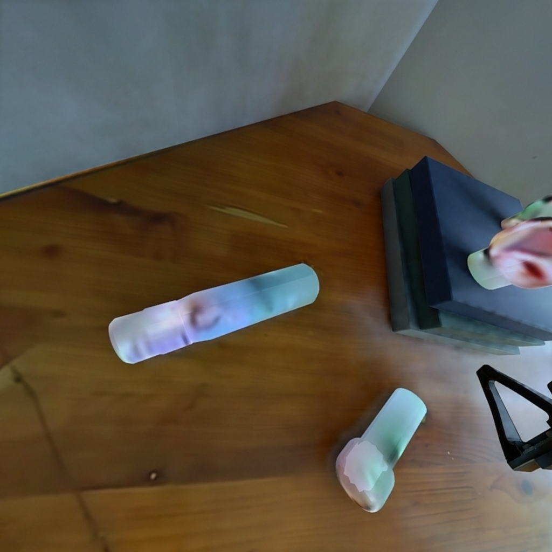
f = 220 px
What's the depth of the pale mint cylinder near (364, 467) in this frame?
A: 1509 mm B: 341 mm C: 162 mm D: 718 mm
C: 162 mm
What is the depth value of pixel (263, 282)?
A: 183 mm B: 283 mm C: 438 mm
A: 183 mm
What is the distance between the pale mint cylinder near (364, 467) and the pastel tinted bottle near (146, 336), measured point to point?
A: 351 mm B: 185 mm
B: 185 mm
